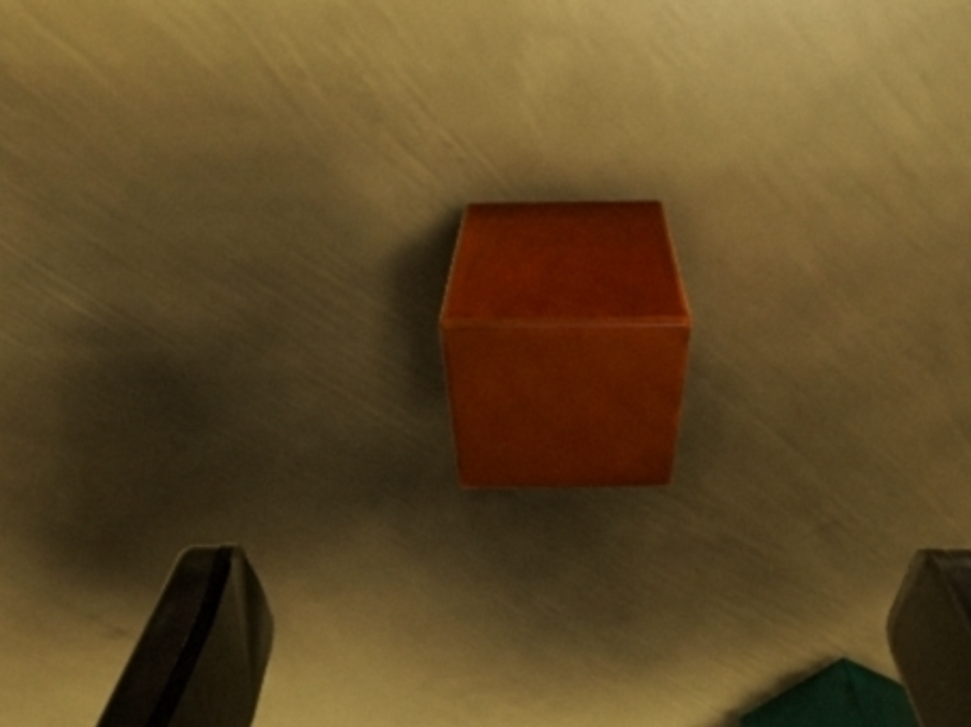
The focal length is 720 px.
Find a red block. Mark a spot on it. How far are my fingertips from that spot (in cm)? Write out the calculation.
Where the fingertips would meet: at (580, 504), depth: about 10.7 cm
Red block: at (588, 344), depth: about 11.3 cm
Ahead = object depth - fingertip depth = 11.3 - 10.7 = 0.6 cm
Right of the fingertips: about 0.1 cm
Down from the fingertips: about -2.3 cm
Straight-line distance = sqrt(ahead^2 + right^2 + down^2) = sqrt(0.6^2 + 0.1^2 + (-2.3)^2) = 2.4 cm
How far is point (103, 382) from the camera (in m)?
0.17
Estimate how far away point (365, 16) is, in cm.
12.4
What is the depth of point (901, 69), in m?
0.13
